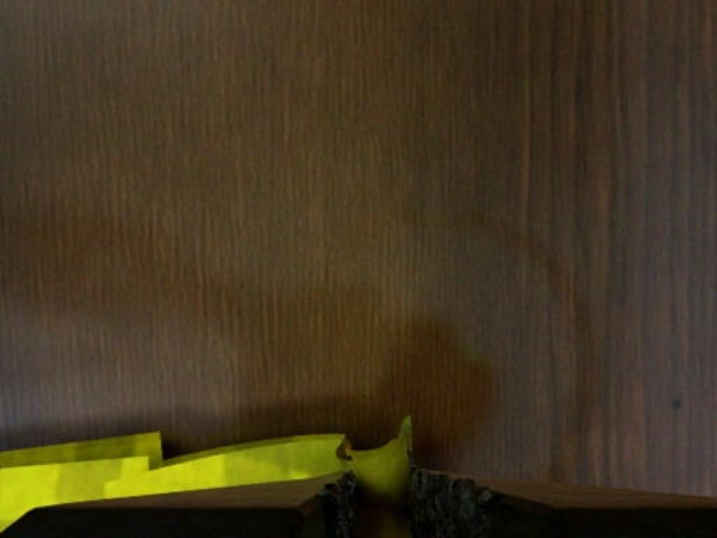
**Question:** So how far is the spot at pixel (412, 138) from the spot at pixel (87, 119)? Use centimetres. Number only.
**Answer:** 8.1

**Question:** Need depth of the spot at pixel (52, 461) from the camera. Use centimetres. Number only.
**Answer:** 10.7

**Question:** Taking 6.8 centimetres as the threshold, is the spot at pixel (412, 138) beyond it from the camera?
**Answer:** Yes.

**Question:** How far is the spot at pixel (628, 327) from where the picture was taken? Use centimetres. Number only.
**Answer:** 11.8

